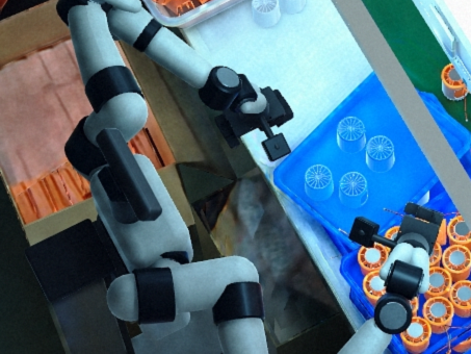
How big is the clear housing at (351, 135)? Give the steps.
Real size ~ 7.3 cm
Edge pixels: (351, 116), (351, 153)
Size in pixels = 153 - 116 = 37 px
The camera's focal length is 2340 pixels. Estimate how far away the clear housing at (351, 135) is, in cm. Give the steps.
Distance = focal length * real size / size in pixels = 2340 * 7.3 / 37 = 461.7 cm
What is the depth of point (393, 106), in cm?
463.1
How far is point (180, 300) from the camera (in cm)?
395.1
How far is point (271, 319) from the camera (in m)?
4.926
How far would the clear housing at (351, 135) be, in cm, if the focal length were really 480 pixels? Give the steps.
Distance = focal length * real size / size in pixels = 480 * 7.3 / 37 = 94.7 cm
